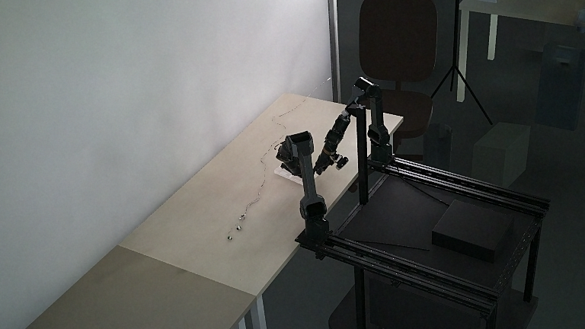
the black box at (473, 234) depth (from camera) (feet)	9.9
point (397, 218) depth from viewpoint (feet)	10.6
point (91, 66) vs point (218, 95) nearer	point (91, 66)
